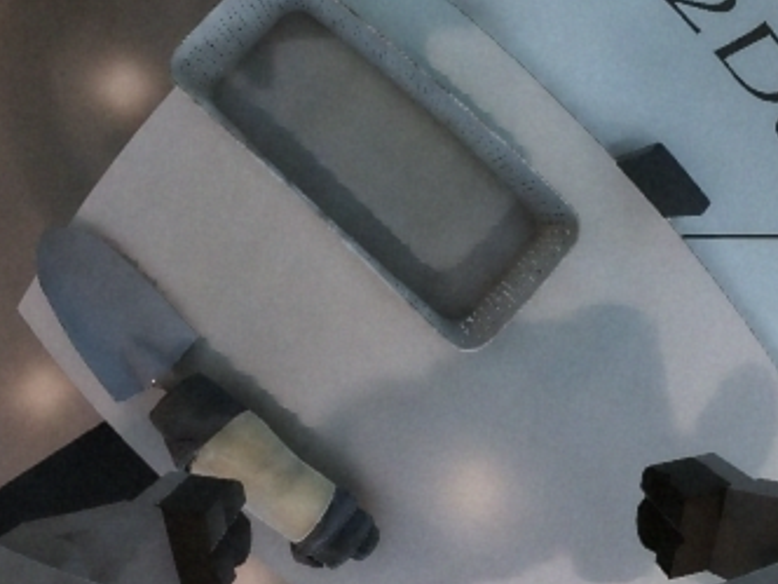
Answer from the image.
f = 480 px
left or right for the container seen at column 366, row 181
left
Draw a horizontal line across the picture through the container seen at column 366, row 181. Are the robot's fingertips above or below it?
below
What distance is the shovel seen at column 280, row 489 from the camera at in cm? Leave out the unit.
25.4
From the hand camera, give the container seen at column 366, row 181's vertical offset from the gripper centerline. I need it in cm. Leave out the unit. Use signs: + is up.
9.5
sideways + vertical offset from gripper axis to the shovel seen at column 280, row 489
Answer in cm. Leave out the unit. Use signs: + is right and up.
[-8.9, -9.0]
